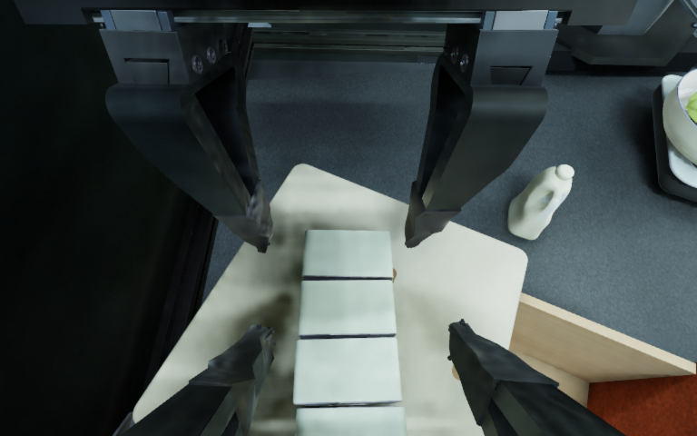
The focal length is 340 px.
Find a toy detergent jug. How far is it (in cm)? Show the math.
Position in the image: (531, 222)
Edge pixels: (515, 235), (561, 164)
Apparent size = sqrt((561 - 515)^2 + (235 - 164)^2) = 85 px
True size ≈ 7.0 cm
Depth = focal length * true size / apparent size = 340 * 7.0 / 85 = 28.0 cm
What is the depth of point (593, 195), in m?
0.331
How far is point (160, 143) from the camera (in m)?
0.098
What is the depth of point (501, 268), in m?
0.180
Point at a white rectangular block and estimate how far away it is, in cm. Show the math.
Position in the image: (352, 375)
Edge pixels: (294, 373), (399, 370)
Apparent size = sqrt((399 - 294)^2 + (373 - 370)^2) = 105 px
True size ≈ 3.7 cm
Depth = focal length * true size / apparent size = 340 * 3.7 / 105 = 12.0 cm
